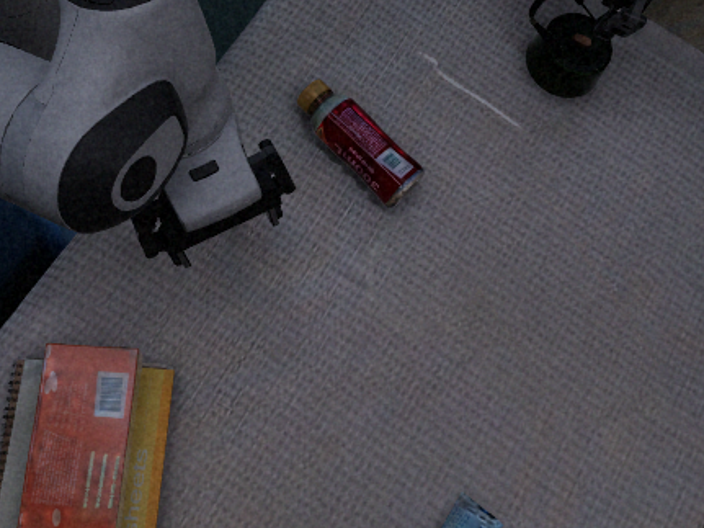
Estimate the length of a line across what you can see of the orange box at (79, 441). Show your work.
Physical size ≈ 9.0 cm
Edges: (31, 435), (130, 448)
Size in the image = √((130 - 31)² + (448 - 435)²) = 100 px
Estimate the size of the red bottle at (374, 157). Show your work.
Physical size ≈ 14.8 cm
Edges: (316, 99), (409, 192)
Size in the image = √((409 - 316)² + (192 - 99)²) = 132 px
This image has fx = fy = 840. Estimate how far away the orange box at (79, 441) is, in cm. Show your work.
Depth = focal length × physical size / size in the image = 840 × 9.0 / 100 = 75.6 cm
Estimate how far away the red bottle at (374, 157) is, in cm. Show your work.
Depth = focal length × physical size / size in the image = 840 × 14.8 / 132 = 94.2 cm
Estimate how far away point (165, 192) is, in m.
0.607
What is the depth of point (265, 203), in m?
0.646
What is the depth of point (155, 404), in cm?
83.8
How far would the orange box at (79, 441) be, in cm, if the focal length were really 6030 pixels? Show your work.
Depth = focal length × physical size / size in the image = 6030 × 9.0 / 100 = 542.7 cm
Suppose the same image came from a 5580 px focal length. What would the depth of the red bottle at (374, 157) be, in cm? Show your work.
Depth = focal length × physical size / size in the image = 5580 × 14.8 / 132 = 625.6 cm
